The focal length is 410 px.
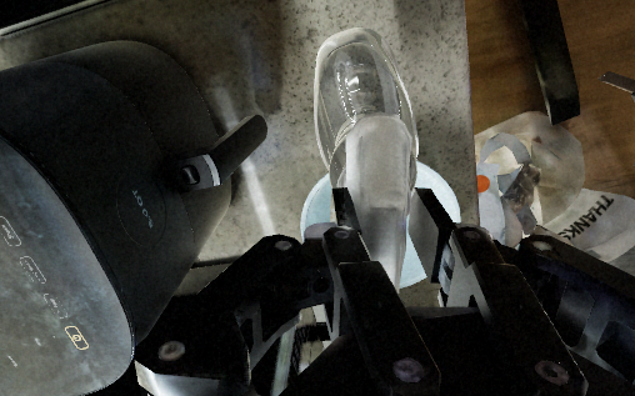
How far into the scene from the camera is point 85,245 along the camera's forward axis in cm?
26.7

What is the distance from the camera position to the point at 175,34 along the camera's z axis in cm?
48.0

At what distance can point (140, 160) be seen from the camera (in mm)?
342

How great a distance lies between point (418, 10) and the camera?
0.461 metres

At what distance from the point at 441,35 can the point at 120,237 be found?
0.392 meters

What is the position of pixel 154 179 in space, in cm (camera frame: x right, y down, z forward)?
(-14.5, -1.6, 35.7)

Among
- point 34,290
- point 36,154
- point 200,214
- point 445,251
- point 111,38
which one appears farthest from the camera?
point 111,38

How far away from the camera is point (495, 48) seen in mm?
1284

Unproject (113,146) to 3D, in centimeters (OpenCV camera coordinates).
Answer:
(-16.0, -4.0, 31.4)

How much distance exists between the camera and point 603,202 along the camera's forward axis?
3.944ft

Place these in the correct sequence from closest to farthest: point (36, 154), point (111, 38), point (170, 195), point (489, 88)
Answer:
point (36, 154) < point (170, 195) < point (111, 38) < point (489, 88)

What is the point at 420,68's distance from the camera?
19.14 inches

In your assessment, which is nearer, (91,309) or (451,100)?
(91,309)

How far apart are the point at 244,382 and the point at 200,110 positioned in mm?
439

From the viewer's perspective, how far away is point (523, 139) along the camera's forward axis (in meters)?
1.164

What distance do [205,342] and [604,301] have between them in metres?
0.099

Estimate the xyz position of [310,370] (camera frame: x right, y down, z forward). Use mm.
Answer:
(-2, 37, 87)

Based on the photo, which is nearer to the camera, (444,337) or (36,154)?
(444,337)

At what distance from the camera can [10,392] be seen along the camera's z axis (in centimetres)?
33.0

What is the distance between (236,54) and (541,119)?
44.95 inches

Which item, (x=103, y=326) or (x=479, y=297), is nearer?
(x=479, y=297)

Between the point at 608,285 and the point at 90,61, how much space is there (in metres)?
0.405

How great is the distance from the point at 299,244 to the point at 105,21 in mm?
485
